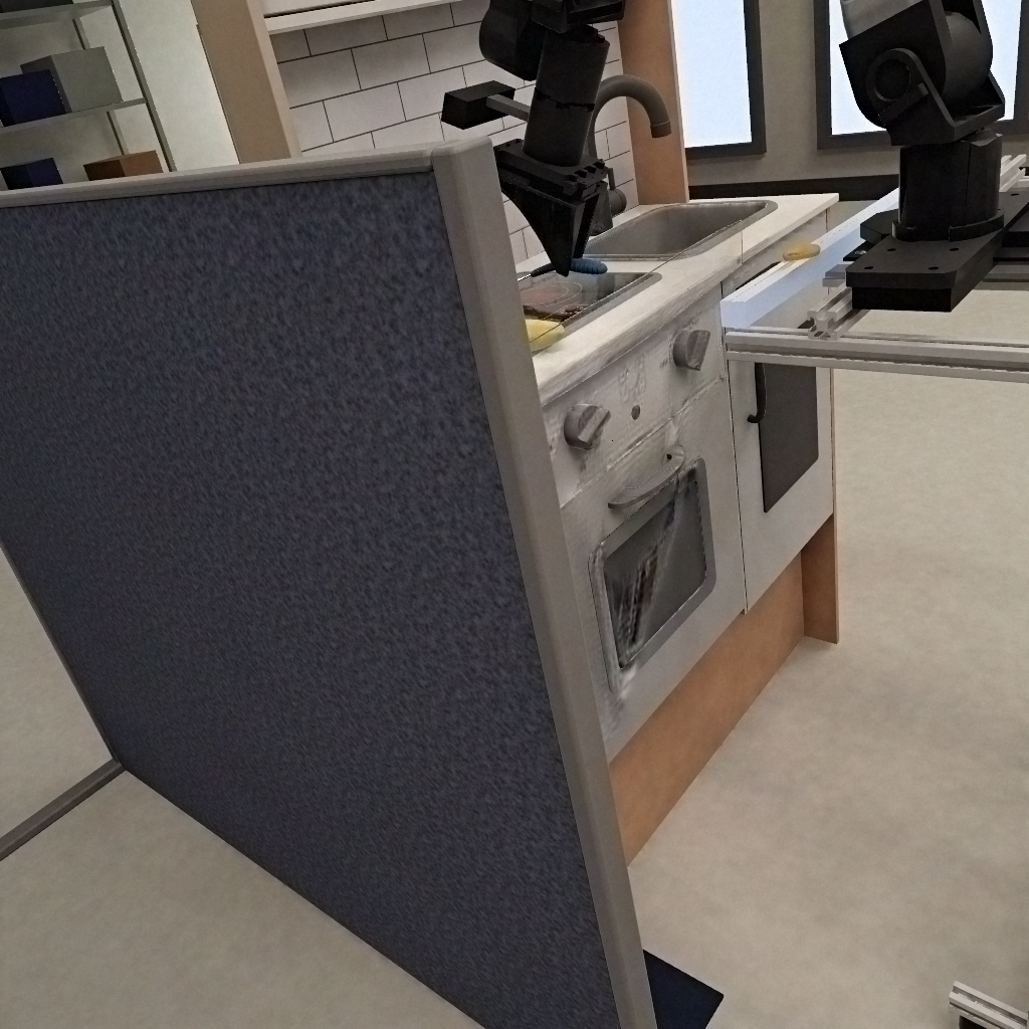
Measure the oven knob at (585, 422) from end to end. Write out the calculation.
True size ≈ 3.9 cm
Edge pixels: (577, 448), (592, 405)
Apparent size = √((592 − 577)² + (448 − 405)²) = 46 px
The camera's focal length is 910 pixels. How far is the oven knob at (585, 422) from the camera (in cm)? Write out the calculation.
Depth = focal length × true size ÷ apparent size = 910 × 3.9 ÷ 46 = 77.2 cm
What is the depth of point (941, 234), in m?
0.609
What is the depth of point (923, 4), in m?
0.550
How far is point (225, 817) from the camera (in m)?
1.220
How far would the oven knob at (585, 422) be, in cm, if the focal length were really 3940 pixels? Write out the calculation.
Depth = focal length × true size ÷ apparent size = 3940 × 3.9 ÷ 46 = 334.0 cm
